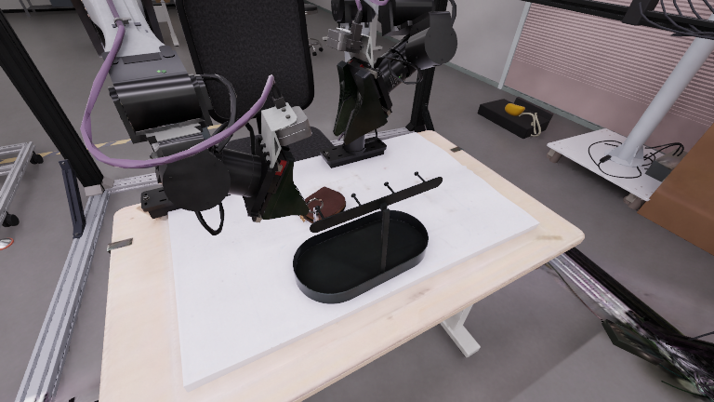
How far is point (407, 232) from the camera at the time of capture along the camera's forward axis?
70.0 cm

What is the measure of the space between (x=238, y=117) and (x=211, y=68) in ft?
0.719

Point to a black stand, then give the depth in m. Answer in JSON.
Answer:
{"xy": [374, 251], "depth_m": 0.653}

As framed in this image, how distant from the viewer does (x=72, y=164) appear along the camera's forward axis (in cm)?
157.0

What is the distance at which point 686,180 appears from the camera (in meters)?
1.536

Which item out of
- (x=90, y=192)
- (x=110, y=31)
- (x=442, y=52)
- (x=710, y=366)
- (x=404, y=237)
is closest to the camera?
(x=110, y=31)

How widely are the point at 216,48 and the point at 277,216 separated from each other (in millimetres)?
1062

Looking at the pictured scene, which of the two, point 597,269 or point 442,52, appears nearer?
point 442,52

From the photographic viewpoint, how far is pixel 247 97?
1.339 meters

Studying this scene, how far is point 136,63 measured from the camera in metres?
0.312

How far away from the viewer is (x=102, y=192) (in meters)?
1.682

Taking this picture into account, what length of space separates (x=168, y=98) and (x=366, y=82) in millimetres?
271

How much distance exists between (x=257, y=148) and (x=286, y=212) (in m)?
0.101

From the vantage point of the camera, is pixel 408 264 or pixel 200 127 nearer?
pixel 200 127

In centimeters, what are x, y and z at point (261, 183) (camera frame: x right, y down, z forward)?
(-11.8, -2.1, 38.2)

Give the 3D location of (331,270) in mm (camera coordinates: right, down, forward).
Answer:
(-51, 138, 613)

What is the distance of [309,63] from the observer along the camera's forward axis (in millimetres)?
1339

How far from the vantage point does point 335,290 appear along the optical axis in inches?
22.73
